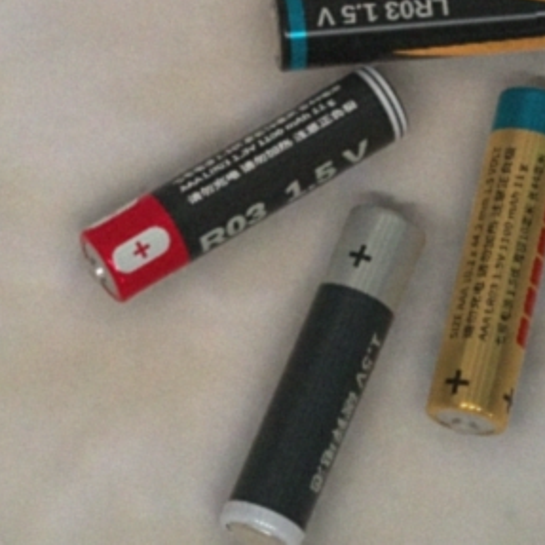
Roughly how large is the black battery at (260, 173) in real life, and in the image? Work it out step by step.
Actual size ≈ 4.3 cm
Edges: (89, 274), (396, 94)
Apparent size = √((396 − 89)² + (274 − 94)²) = 356 px
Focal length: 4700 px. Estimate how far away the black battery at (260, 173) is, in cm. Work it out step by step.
Depth = focal length × actual size ÷ apparent size = 4700 × 4.3 ÷ 356 = 56.8 cm
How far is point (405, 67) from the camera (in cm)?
57.9
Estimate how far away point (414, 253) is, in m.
0.563
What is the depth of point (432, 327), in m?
0.568
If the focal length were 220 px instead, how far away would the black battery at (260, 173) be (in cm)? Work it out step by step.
Depth = focal length × actual size ÷ apparent size = 220 × 4.3 ÷ 356 = 2.7 cm
